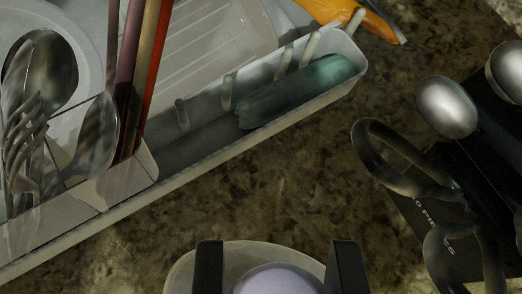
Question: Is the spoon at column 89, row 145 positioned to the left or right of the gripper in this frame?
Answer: Left.

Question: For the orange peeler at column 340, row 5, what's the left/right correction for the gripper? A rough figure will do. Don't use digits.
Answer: Right by seven centimetres.

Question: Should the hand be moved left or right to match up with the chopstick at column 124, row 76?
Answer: Left.

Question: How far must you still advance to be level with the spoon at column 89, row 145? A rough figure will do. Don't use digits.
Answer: Twelve centimetres.

